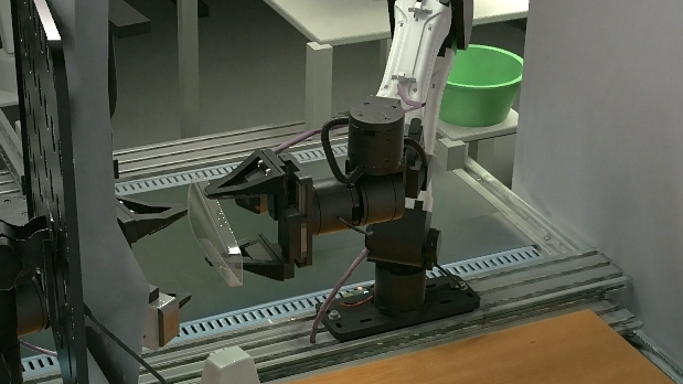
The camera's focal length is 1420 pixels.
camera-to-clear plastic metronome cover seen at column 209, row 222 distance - 1.38 m.
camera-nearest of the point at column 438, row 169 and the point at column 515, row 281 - The point at column 515, row 281.
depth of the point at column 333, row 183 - 1.44 m.
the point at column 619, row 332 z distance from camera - 1.78 m.
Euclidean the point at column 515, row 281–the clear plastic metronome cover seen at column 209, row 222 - 0.59 m.
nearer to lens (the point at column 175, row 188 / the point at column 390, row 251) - The point at column 390, row 251.
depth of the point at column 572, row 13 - 1.89 m.
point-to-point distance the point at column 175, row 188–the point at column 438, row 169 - 0.39 m.
